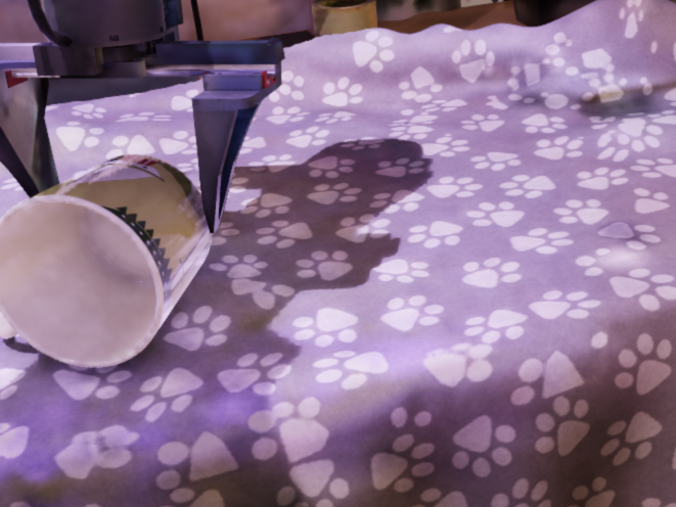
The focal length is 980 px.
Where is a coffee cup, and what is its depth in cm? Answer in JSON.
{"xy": [76, 238], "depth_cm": 53.3}
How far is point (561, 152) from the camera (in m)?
0.68
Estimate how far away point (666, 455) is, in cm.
54.8
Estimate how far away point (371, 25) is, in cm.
94.2
